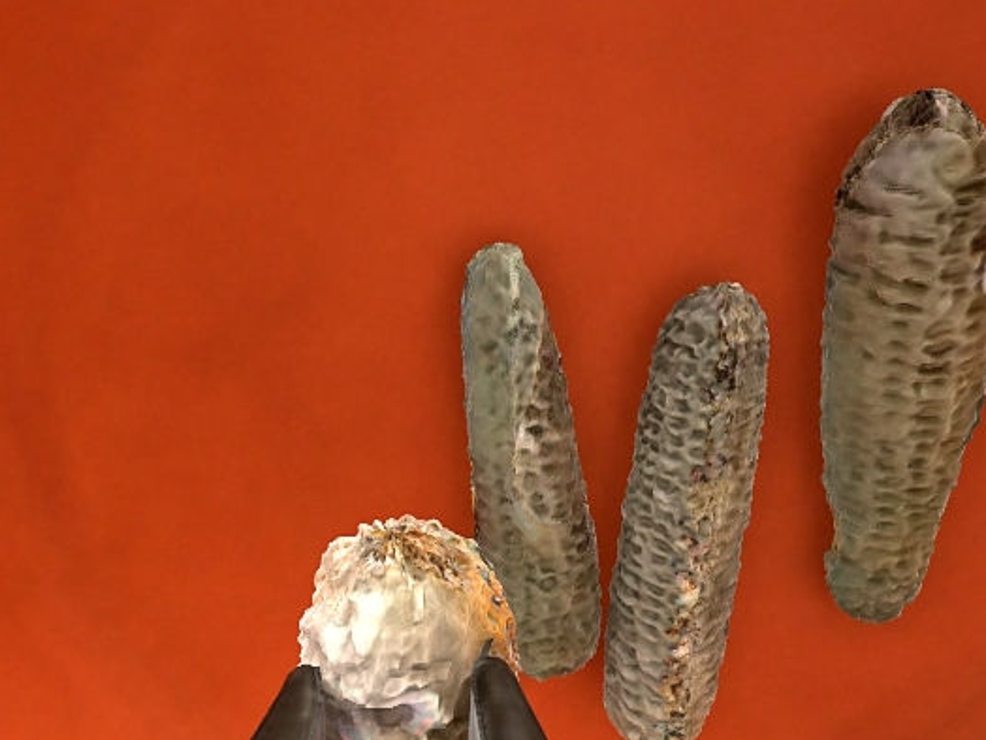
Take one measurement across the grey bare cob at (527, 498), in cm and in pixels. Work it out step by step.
Real size ≈ 10.5 cm
Edges: (480, 248), (562, 677)
Apparent size = √((562 − 480)² + (677 − 248)²) = 437 px
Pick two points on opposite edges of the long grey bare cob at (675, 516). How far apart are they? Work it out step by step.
Real size ≈ 2.8 cm
Edges: (621, 507), (744, 529)
Apparent size = √((744 − 621)² + (529 − 507)²) = 125 px
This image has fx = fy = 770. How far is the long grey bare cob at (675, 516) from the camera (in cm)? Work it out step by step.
Depth = focal length × real size ÷ apparent size = 770 × 2.8 ÷ 125 = 17.2 cm
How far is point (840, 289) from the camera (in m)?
0.156
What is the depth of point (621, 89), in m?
0.160
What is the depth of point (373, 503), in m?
0.206
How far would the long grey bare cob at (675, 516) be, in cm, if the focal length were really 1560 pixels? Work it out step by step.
Depth = focal length × real size ÷ apparent size = 1560 × 2.8 ÷ 125 = 34.9 cm
